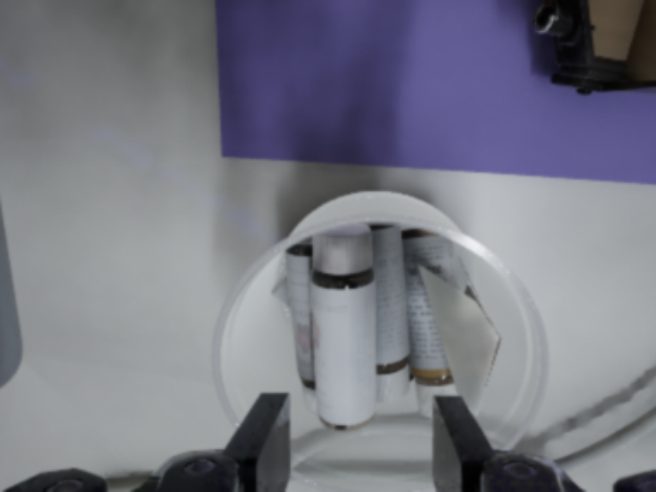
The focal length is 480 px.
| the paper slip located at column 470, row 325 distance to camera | 185 mm |
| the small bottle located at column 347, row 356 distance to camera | 174 mm |
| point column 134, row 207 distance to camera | 235 mm |
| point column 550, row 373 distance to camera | 248 mm |
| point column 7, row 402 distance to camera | 283 mm |
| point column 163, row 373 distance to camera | 268 mm |
